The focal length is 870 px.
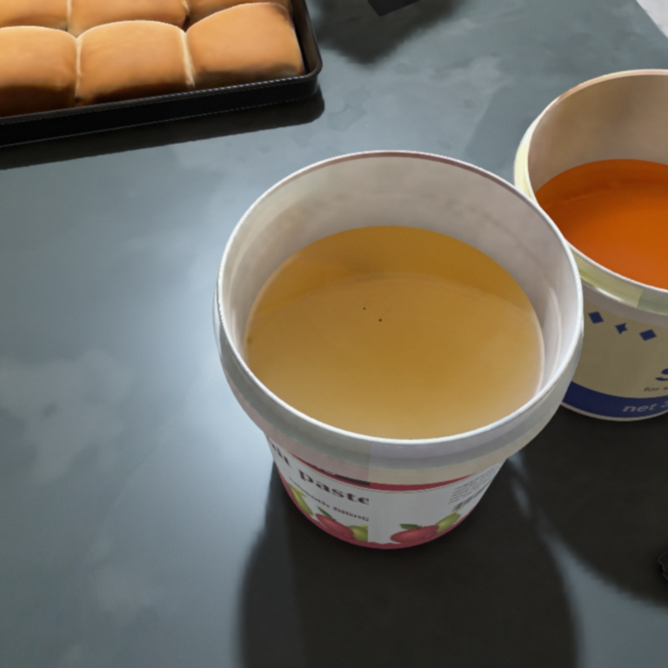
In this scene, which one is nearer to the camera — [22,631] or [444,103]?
[22,631]

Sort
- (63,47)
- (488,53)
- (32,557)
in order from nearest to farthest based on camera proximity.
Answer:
1. (32,557)
2. (63,47)
3. (488,53)

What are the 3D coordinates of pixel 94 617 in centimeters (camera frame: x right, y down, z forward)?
(-14.4, 17.1, 52.1)

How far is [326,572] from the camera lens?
534mm

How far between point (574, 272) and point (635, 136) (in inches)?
7.81

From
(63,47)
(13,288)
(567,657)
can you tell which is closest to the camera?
(567,657)

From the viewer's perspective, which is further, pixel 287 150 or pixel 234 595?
pixel 287 150

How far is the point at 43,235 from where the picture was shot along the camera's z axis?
682mm

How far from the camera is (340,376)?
461 millimetres

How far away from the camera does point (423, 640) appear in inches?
20.15

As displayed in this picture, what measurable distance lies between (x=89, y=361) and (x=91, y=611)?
7.02 inches

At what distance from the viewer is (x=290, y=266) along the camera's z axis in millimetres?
501

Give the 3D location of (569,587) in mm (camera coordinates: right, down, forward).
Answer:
(143, 154, 528)

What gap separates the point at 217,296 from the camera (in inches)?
16.50

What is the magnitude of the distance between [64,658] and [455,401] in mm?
276

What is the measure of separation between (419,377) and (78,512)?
248 millimetres

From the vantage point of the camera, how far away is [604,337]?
1.643 ft

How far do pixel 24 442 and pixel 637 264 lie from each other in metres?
0.418

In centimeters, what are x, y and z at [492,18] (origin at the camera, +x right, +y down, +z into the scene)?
(15.0, -29.8, 82.0)

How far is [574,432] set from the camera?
584 mm

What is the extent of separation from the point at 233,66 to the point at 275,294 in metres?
0.313

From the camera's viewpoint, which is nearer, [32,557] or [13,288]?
[32,557]

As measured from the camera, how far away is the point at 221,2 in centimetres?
77.1
